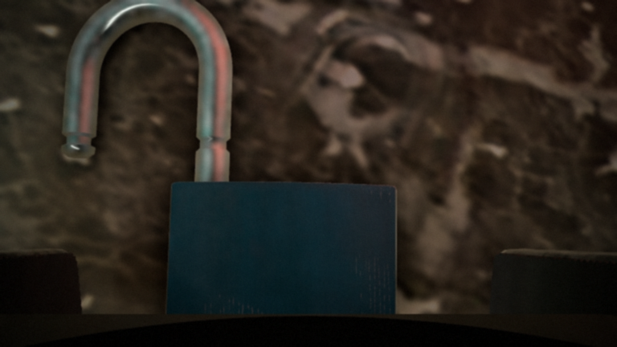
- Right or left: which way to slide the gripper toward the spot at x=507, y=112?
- right
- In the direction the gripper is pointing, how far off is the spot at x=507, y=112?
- 3 cm
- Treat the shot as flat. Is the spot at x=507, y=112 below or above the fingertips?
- above
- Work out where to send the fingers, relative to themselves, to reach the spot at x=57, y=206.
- 4 cm left, 1 cm up, 2 cm forward
